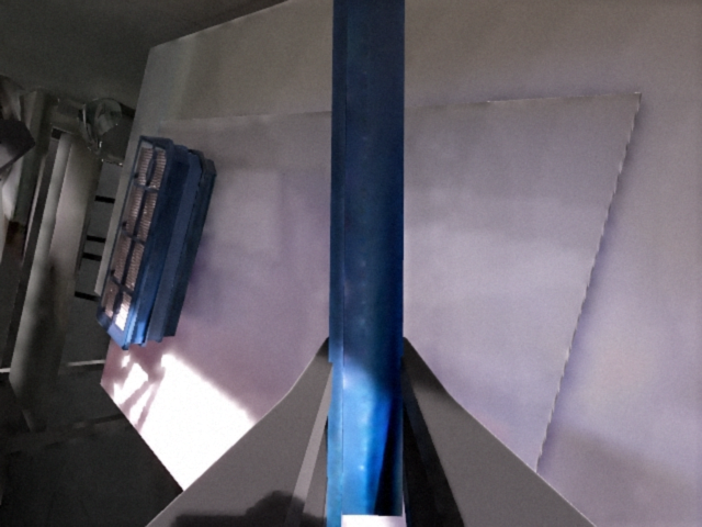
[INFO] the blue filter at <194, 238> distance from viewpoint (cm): 37.0
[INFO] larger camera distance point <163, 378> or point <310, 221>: point <163, 378>
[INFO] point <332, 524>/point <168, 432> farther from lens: point <168, 432>
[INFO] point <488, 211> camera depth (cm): 19.8
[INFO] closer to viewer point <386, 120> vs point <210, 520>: point <210, 520>
